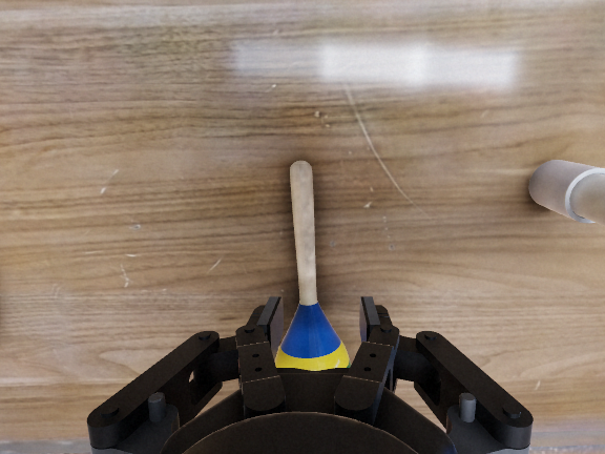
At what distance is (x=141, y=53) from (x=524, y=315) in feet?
1.117

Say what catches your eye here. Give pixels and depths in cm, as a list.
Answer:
- colorful maraca [307,329]: 25.5 cm

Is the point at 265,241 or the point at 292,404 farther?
the point at 265,241

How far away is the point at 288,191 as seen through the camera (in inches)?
10.41

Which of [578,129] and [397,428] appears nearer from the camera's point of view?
[397,428]

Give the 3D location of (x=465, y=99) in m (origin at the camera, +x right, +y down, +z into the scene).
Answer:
(0.110, -0.086, 0.233)

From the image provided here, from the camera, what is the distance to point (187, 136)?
26.0 cm

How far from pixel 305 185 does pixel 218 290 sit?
115 mm

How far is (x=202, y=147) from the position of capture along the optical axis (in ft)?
0.857

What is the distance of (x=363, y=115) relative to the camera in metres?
0.243

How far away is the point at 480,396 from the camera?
4.43 inches

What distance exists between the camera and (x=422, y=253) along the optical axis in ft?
0.880

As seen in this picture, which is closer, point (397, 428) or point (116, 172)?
point (397, 428)

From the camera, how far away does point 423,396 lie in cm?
14.7

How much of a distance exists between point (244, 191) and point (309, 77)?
9.2 cm

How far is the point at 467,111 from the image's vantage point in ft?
0.772

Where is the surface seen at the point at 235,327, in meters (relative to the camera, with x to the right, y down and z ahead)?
(-0.054, 0.083, 0.303)

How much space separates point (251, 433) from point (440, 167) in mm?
223
